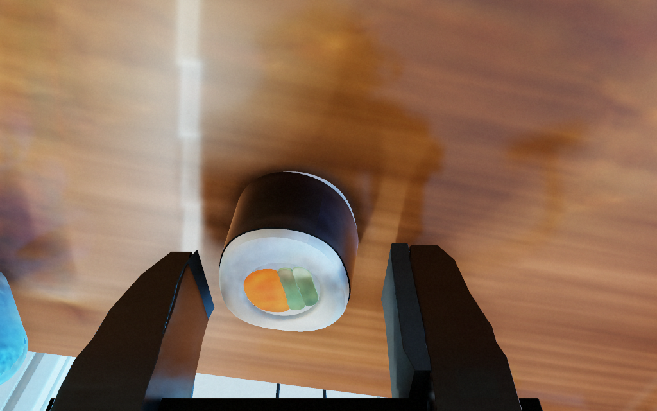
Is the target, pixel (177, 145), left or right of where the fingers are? left
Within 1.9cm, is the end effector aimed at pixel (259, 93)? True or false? false
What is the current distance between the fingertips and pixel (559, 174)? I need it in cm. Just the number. 7.4
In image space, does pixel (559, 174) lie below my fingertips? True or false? false
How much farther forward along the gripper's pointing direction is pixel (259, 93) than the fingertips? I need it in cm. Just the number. 1.7
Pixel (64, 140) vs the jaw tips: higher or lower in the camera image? higher
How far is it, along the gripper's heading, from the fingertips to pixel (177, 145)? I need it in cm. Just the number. 1.6
